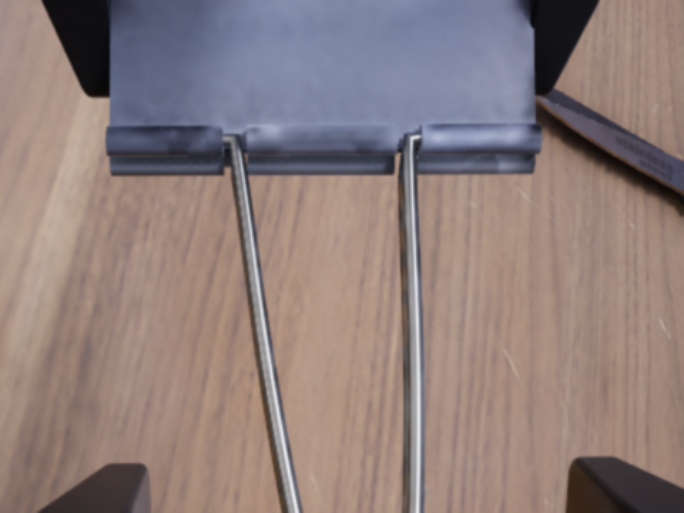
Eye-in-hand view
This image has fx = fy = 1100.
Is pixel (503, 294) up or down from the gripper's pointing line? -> To aim directly at pixel (503, 294), the end effector must shift, in its own frame, down.
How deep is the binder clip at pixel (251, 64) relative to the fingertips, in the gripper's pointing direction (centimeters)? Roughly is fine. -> About 3 cm.
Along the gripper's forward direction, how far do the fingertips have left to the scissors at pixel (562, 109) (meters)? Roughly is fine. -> Looks like 0.33 m.
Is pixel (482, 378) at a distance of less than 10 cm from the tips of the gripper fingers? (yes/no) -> No.
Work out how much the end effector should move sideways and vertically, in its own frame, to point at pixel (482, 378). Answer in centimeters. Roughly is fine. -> Shift 7 cm to the right and 9 cm down.
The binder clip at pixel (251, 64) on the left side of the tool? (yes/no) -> Yes.
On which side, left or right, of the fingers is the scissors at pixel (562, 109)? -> Right.
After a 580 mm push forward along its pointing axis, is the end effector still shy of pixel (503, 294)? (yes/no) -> No.
